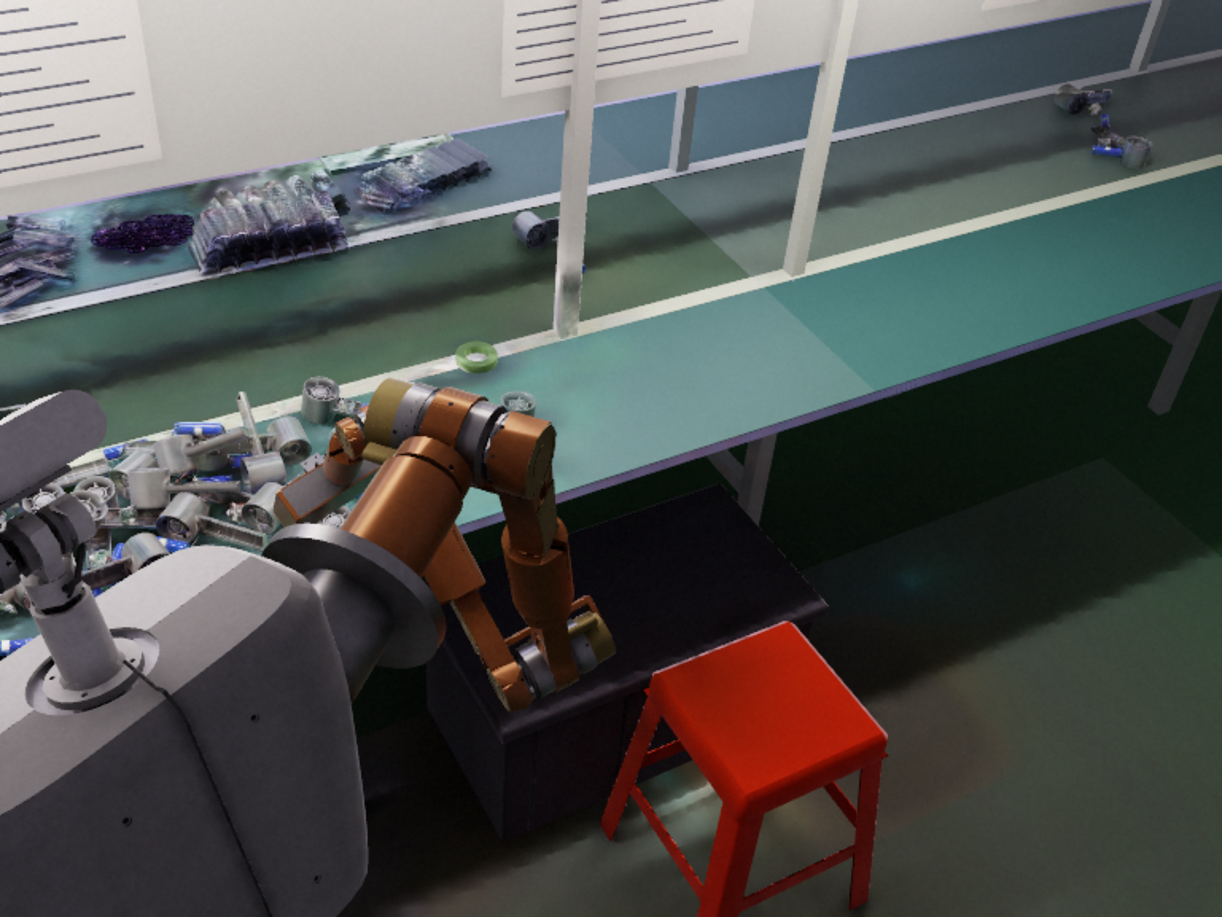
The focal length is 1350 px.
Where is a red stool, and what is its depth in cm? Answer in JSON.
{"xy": [739, 733], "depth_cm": 205.6}
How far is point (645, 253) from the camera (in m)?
2.480
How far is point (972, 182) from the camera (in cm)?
277.6
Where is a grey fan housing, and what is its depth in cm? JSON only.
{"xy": [538, 233], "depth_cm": 245.1}
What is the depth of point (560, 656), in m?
1.528
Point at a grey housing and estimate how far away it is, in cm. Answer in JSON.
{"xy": [180, 515], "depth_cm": 181.0}
